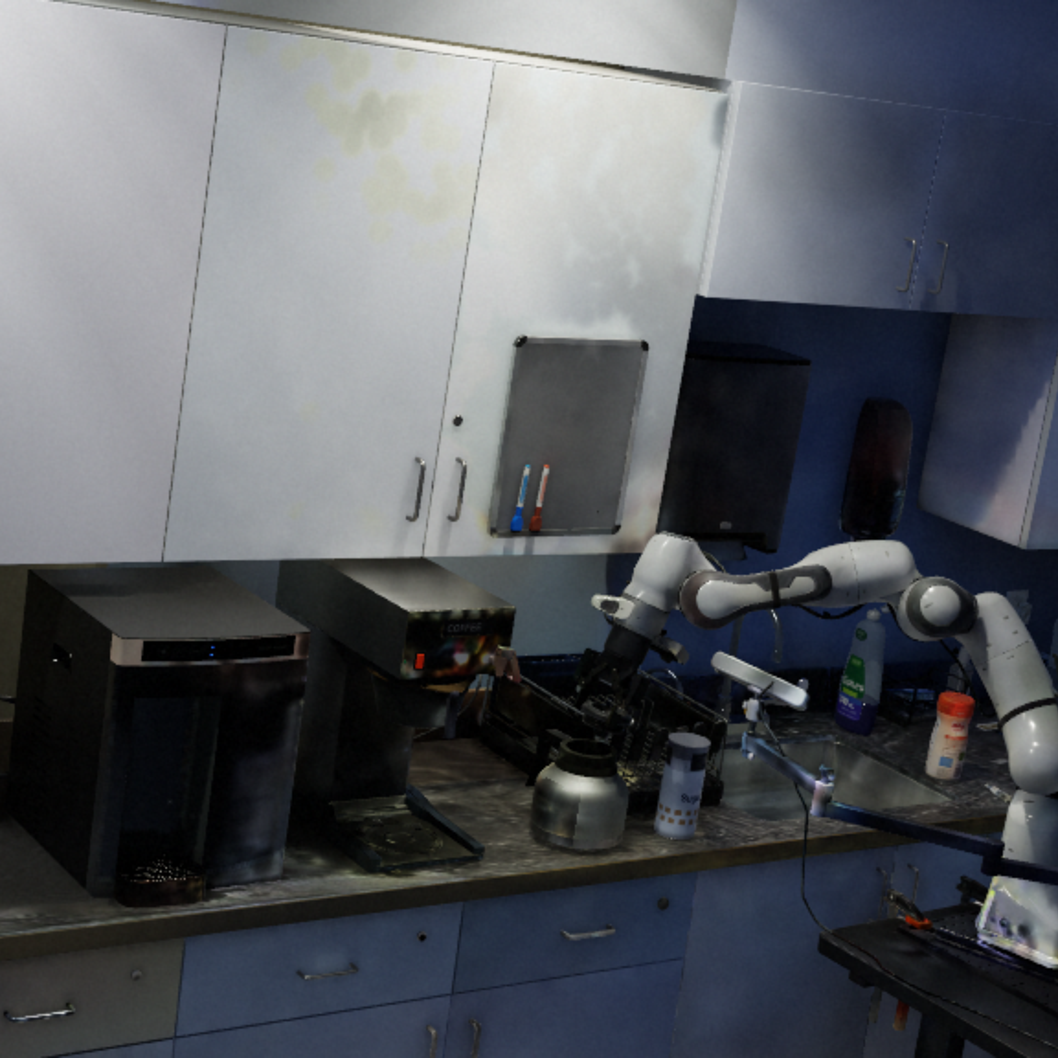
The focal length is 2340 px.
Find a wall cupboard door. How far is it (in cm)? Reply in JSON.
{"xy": [586, 370], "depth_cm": 405.3}
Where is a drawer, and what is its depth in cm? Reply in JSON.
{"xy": [506, 945], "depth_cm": 392.9}
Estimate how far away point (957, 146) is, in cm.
440.8
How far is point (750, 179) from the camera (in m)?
4.131
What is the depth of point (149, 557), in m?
3.658
